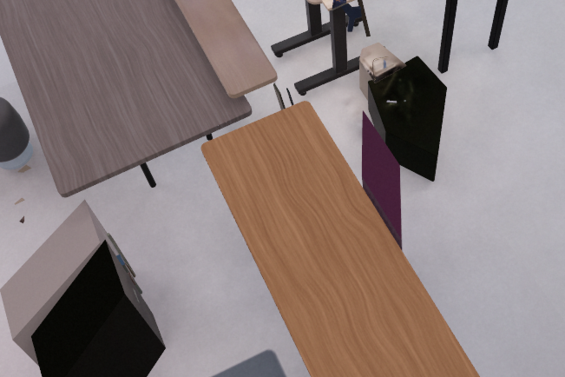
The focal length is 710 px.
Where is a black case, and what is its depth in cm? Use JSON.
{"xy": [400, 100], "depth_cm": 302.7}
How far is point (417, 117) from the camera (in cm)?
297.2
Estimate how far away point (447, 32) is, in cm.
311.1
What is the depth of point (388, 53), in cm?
316.8
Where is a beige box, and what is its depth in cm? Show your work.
Position in the image: (377, 56)
Edges: (359, 79), (390, 51)
Size in the image = √((390 - 359)² + (79 - 51)²) = 42 px
True size ≈ 19.5 cm
Depth = focal length × true size / size in the image = 710 × 19.5 / 42 = 329.6 cm
